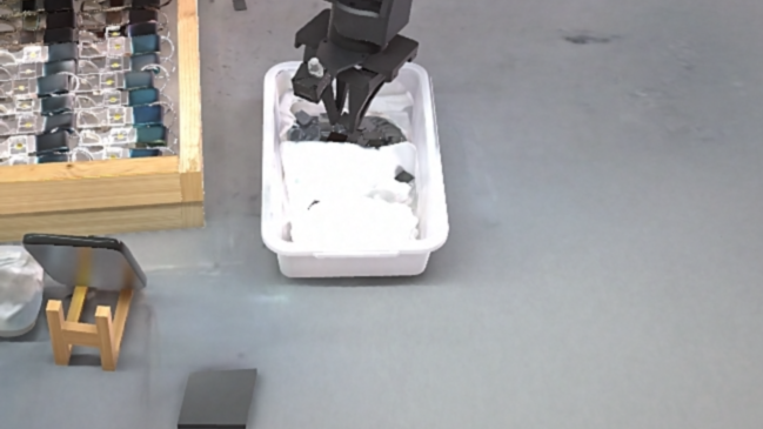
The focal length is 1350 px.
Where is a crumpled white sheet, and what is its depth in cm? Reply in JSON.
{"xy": [343, 180], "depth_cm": 129.6}
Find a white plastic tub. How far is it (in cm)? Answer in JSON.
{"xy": [372, 256], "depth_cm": 117.0}
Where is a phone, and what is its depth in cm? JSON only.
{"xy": [101, 256], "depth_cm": 105.9}
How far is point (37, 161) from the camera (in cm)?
120.8
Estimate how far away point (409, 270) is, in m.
1.216
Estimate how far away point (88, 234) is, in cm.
122.8
